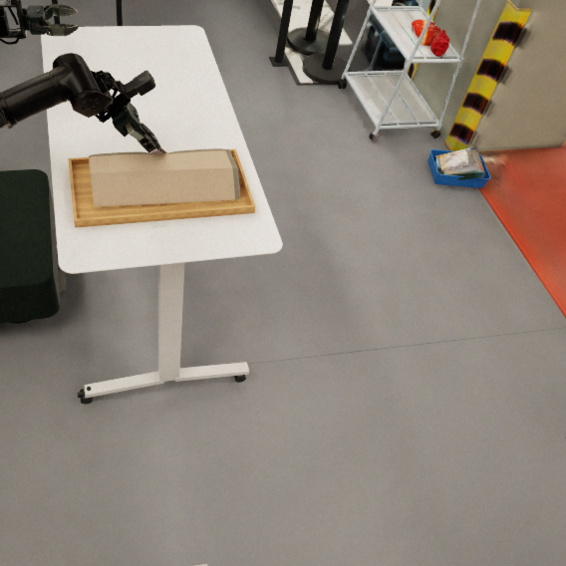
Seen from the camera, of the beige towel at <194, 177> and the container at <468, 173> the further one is the container.
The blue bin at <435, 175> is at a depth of 3.3 meters.
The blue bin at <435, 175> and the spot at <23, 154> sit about 2.1 meters from each other.
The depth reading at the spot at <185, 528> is 1.9 meters.
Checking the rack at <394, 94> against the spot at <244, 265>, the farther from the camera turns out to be the rack at <394, 94>.
